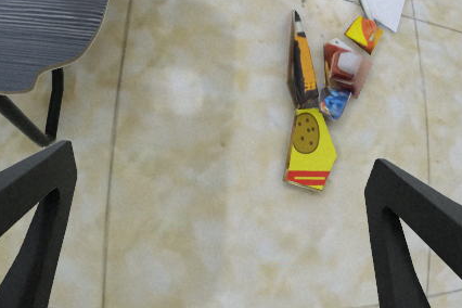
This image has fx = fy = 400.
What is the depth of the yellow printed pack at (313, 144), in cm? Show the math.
Actual size ≈ 10.8 cm
Edges: (306, 188), (319, 112)
Size in the image = √((319 - 306)² + (188 - 112)²) = 77 px
Distance from the camera = focal length × actual size / size in the image = 400 × 10.8 / 77 = 56.1 cm
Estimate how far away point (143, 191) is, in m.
0.488
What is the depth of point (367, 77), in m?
0.604
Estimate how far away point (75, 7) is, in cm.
26.0
